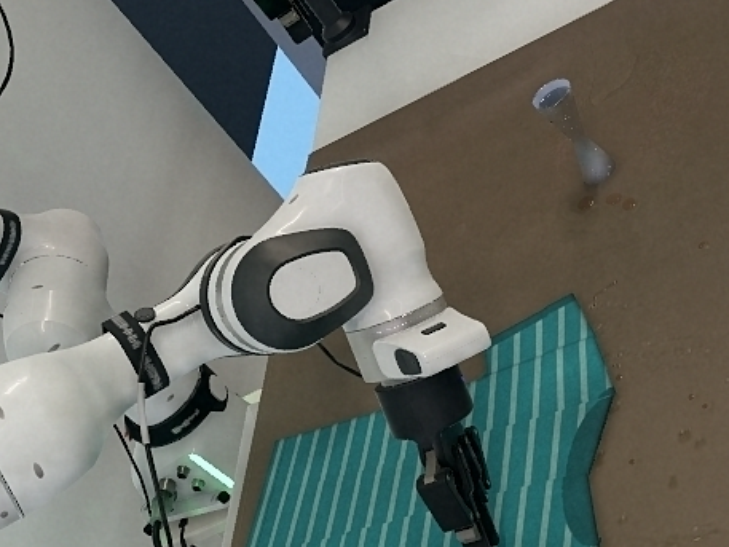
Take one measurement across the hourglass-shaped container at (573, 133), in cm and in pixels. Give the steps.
True size ≈ 12.4 cm
Endpoints: (545, 84), (601, 181)
Apparent size = √((601 - 545)² + (181 - 84)²) = 112 px
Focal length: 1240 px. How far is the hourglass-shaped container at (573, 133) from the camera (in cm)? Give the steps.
Depth = focal length × true size / apparent size = 1240 × 12.4 / 112 = 137.3 cm
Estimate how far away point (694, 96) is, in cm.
137.8
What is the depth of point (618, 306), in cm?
124.6
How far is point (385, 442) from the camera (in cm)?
131.6
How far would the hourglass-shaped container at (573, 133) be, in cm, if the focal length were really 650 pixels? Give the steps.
Depth = focal length × true size / apparent size = 650 × 12.4 / 112 = 72.0 cm
